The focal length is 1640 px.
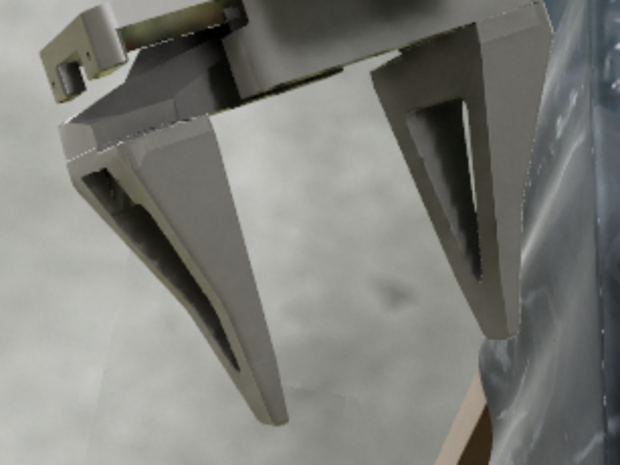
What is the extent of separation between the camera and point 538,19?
1.225 feet

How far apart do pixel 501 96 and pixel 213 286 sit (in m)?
0.08

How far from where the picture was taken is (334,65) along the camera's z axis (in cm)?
35.7

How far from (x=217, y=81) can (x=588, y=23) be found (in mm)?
182

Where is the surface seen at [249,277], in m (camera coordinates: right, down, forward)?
(-0.013, 0.010, 0.362)

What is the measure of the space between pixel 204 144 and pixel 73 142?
0.05m

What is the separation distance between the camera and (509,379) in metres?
0.59

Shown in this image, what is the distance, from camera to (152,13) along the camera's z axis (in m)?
0.35

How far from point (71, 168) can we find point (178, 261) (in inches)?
1.37

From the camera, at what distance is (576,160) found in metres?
0.53

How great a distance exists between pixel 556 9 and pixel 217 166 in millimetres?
267

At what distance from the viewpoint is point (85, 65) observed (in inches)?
14.04

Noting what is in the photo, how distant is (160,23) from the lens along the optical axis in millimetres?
364

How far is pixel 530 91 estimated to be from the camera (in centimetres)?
37.8

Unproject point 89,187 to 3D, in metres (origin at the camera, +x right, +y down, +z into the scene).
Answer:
(-0.053, -0.011, 0.390)

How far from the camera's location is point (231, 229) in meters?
0.36

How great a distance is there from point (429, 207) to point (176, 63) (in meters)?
0.07

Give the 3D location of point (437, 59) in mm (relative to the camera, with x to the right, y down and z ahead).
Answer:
(30, -41, 391)
